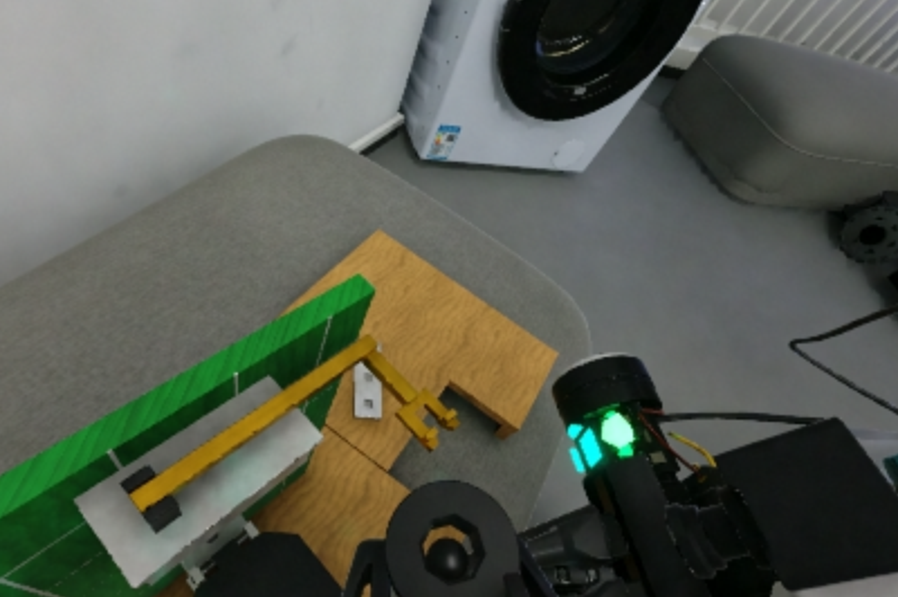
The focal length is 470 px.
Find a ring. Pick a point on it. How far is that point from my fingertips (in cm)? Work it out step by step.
Where the fingertips would meet: pixel (447, 545), depth ~ 8.8 cm
Ring: pixel (436, 510), depth ~ 8.6 cm
Forward = object depth - fingertip depth = 8.6 - 8.8 = -0.2 cm
Right of the fingertips ~ -0.2 cm
Down from the fingertips ~ -0.7 cm
Straight-line distance = sqrt(forward**2 + right**2 + down**2) = sqrt((-0.2)**2 + (-0.2)**2 + (-0.7)**2) = 0.8 cm
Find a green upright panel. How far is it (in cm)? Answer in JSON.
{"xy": [270, 393], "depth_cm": 16.1}
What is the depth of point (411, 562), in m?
0.081
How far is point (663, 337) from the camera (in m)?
1.149
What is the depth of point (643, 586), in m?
0.159
